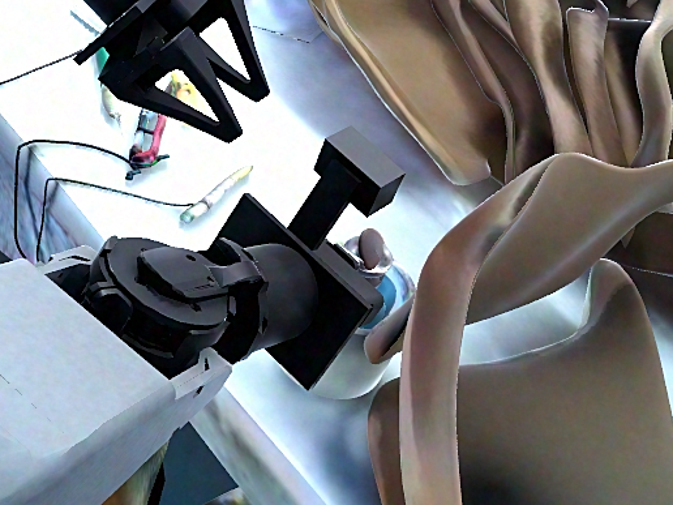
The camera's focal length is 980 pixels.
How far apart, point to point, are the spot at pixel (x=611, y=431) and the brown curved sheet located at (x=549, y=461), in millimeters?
57mm.
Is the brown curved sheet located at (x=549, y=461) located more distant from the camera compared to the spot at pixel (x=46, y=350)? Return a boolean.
True
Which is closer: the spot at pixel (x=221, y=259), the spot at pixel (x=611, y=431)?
The spot at pixel (x=221, y=259).
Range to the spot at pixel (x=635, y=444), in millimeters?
679mm.
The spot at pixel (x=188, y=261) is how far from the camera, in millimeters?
466mm.
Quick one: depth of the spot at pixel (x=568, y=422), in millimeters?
700mm.
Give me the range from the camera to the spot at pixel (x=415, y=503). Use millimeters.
575mm.
